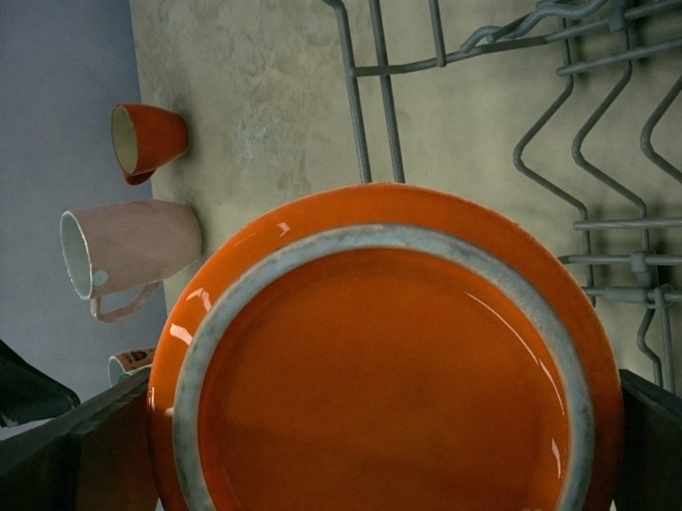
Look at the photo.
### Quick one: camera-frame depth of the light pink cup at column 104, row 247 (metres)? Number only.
0.615

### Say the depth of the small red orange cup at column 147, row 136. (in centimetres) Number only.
62.5

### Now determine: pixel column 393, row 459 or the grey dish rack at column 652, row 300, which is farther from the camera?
grey dish rack at column 652, row 300

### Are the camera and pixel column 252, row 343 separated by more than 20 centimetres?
no

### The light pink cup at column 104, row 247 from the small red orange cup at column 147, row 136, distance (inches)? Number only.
4.2

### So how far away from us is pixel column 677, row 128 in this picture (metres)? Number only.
0.289

